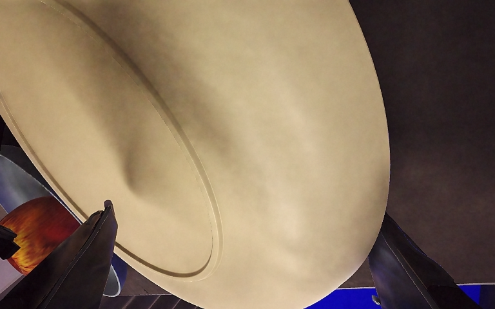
**Question:** What's the camera's distance to point (53, 192)?
**Answer:** approx. 11.2 inches

**Question:** Between point (121, 225) and point (31, 191), which lies closer to the gripper fingers?
**Answer:** point (121, 225)

**Question:** Sideways move to line up with point (53, 192), please.
**Answer:** 6.0 inches to the left

